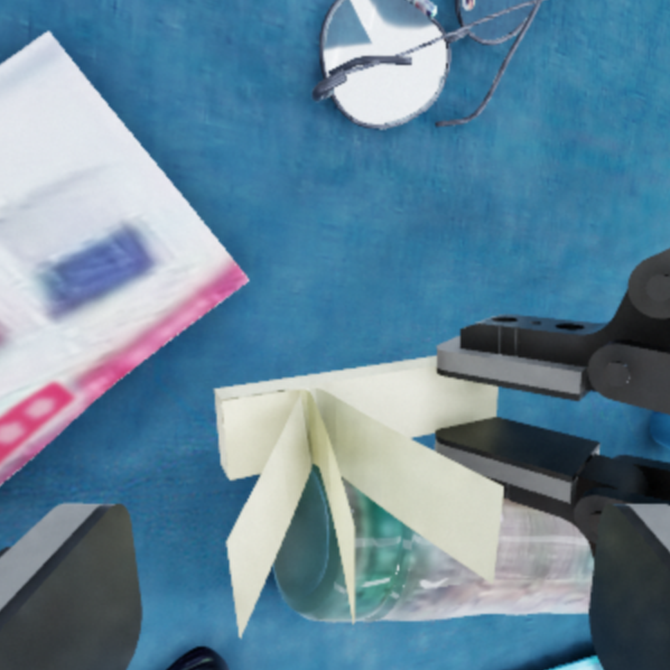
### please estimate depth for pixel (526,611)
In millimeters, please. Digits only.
238

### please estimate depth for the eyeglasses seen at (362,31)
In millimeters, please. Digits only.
209

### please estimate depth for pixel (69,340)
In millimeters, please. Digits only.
177

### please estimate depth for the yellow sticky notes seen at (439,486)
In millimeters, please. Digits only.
98

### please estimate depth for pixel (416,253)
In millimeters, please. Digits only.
240

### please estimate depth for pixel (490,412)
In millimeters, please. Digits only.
152

